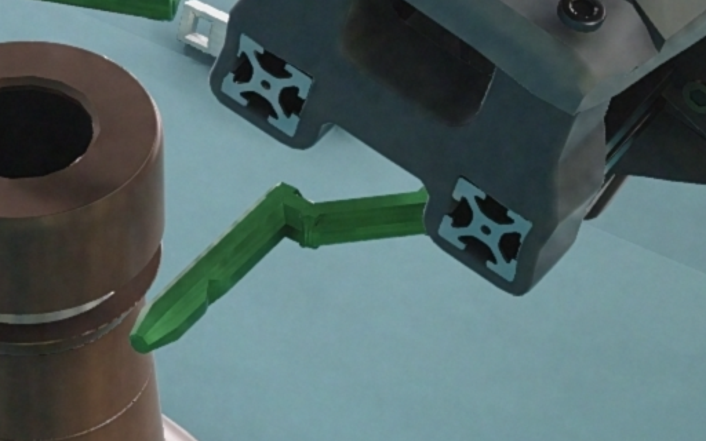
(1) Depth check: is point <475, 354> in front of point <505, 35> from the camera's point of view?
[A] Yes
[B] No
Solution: [B] No
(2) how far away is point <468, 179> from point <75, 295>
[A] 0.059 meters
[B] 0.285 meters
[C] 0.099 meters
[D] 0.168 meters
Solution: [D] 0.168 meters
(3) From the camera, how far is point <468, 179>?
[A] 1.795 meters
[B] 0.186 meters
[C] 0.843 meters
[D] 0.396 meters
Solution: [D] 0.396 meters
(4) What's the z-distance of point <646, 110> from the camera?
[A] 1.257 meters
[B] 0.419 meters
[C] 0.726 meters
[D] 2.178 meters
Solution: [B] 0.419 meters
